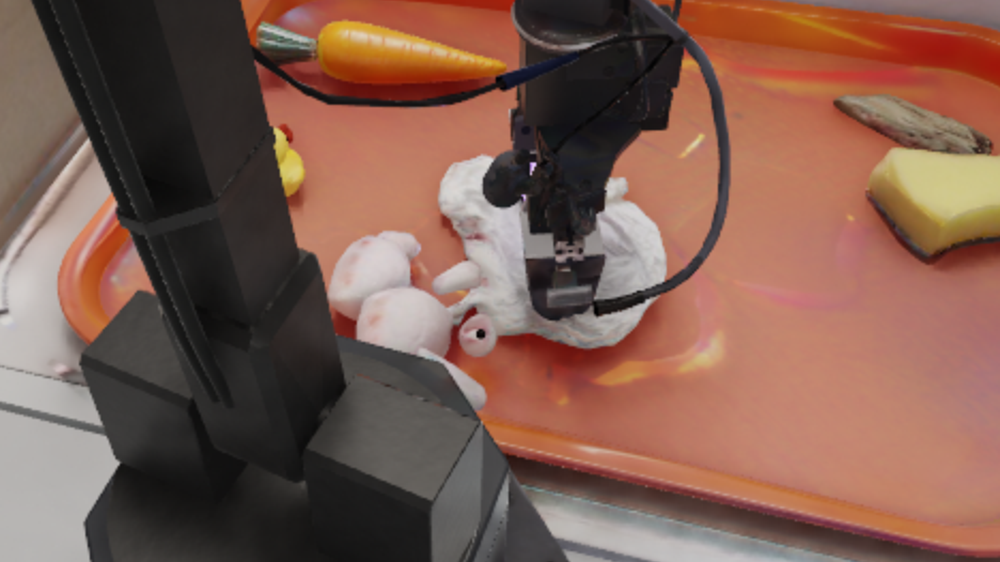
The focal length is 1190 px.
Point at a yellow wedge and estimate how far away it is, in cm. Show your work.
Pixel: (911, 201)
Endpoints: (955, 250), (960, 156)
Size in the image = √((960 - 955)² + (250 - 156)²) = 94 px
Actual size ≈ 4.0 cm
Depth = focal length × actual size / size in the image = 1190 × 4.0 / 94 = 50.6 cm
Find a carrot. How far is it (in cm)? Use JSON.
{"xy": [353, 58], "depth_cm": 57.5}
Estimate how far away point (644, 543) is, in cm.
42.2
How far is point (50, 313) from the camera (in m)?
0.514
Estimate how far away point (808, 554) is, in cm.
41.5
